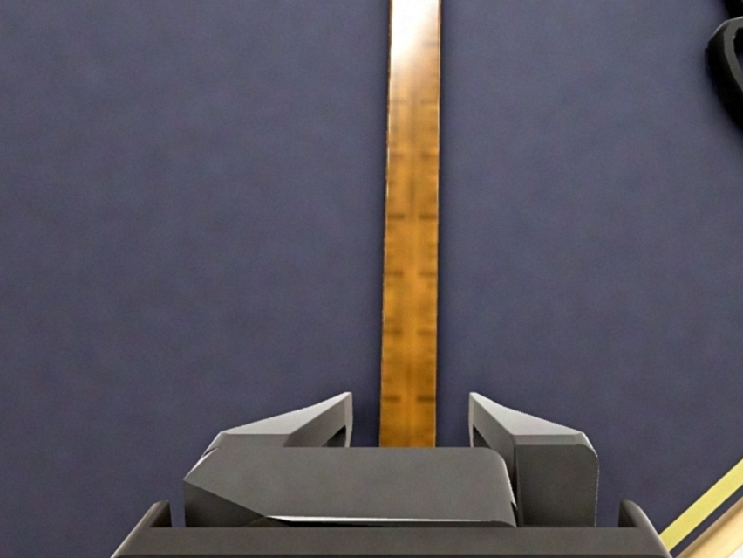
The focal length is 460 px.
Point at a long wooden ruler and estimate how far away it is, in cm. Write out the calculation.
Position in the image: (411, 368)
Edges: (387, 113), (439, 114)
Apparent size = sqrt((439 - 387)**2 + (114 - 113)**2) = 52 px
Real size ~ 2.3 cm
Depth = focal length * real size / apparent size = 460 * 2.3 / 52 = 20.3 cm
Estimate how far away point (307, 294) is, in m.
0.199
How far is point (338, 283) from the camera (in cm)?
19.9
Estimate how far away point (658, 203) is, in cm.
20.2
